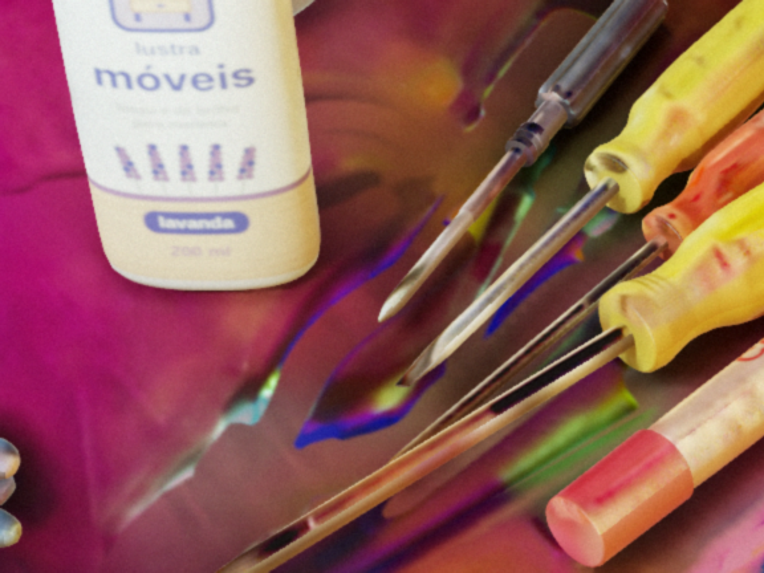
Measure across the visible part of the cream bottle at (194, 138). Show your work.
True size: about 6.3 cm
Edges: (82, 153), (307, 125)
Size in the image = sqrt((307 - 82)^2 + (153 - 125)^2) = 227 px
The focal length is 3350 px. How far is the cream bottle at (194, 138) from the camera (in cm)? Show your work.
Depth = focal length * true size / size in the image = 3350 * 6.3 / 227 = 93.0 cm
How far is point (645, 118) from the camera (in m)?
0.965
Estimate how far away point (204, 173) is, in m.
0.920
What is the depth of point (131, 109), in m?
0.905
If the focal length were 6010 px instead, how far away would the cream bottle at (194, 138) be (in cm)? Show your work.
Depth = focal length * true size / size in the image = 6010 * 6.3 / 227 = 166.8 cm
